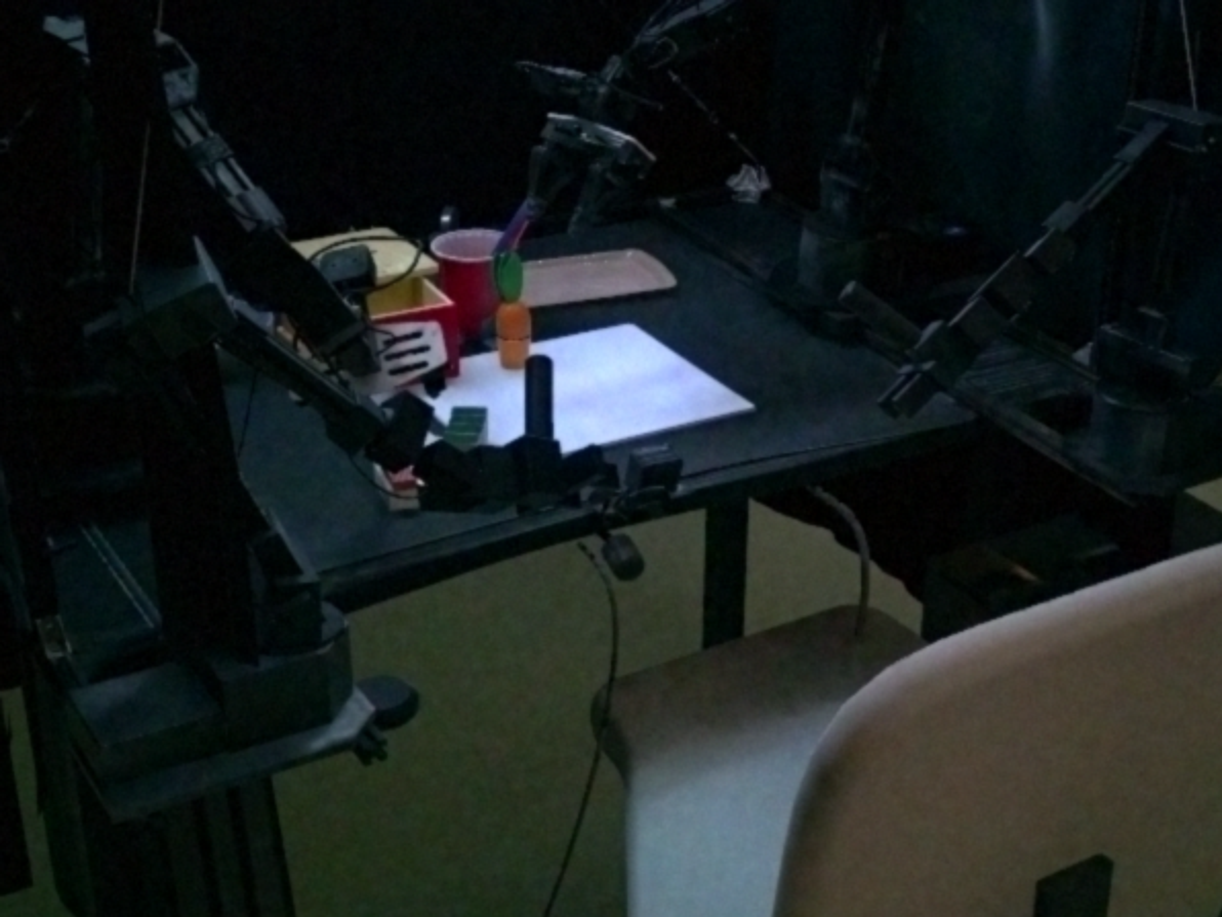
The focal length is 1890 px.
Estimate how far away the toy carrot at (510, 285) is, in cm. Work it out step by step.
Physical size ≈ 9.7 cm
Edge pixels: (508, 252), (514, 338)
Apparent size = √((514 - 508)² + (338 - 252)²) = 86 px
Depth = focal length · physical size / apparent size = 1890 · 9.7 / 86 = 213.2 cm
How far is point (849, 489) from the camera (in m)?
2.832
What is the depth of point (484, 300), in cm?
222.3
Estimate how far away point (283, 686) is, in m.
1.457
